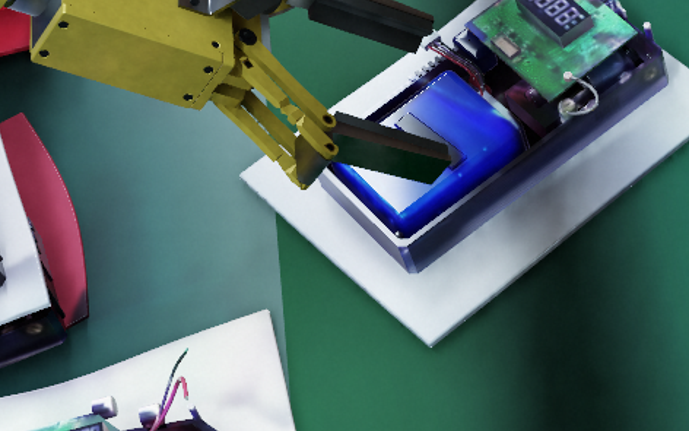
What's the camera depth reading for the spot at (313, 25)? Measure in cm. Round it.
Around 159 cm.
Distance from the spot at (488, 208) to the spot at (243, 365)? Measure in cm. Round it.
Around 17 cm.
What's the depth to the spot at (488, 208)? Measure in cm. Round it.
Around 145 cm.
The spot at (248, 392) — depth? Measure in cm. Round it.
Around 143 cm.
